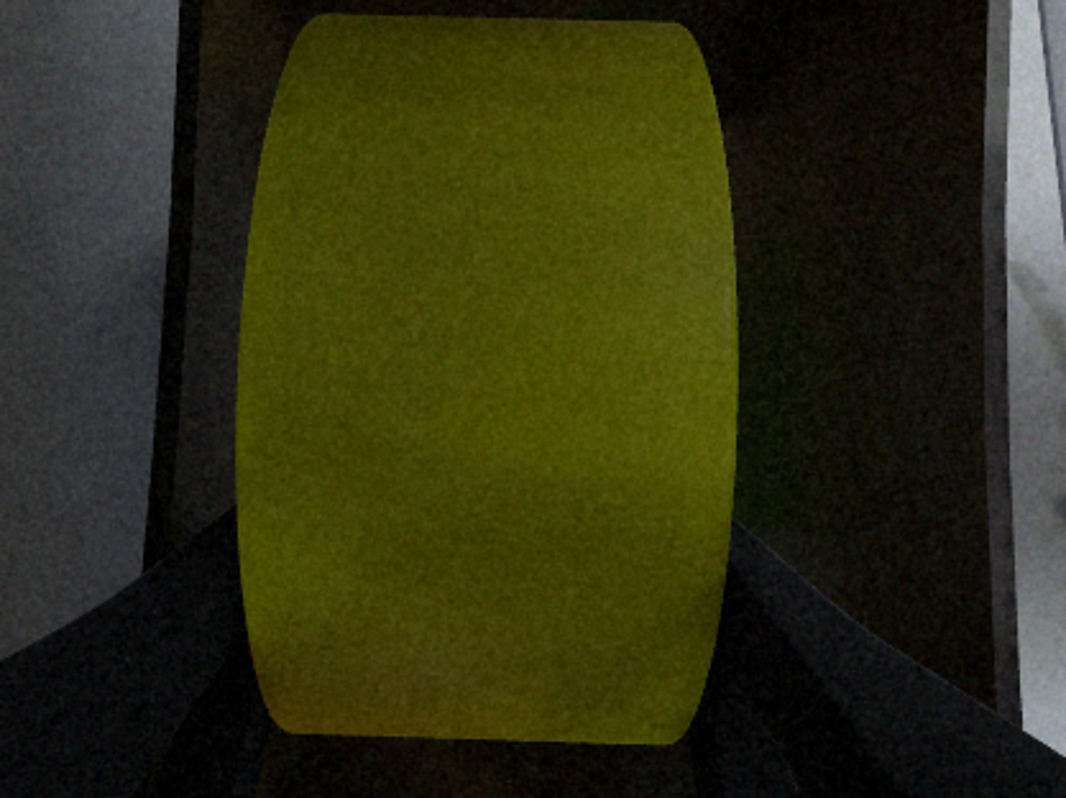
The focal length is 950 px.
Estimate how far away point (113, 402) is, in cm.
24.9
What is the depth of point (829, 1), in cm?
14.7
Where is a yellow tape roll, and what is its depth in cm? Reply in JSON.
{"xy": [423, 185], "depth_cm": 9.1}
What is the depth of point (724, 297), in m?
0.087
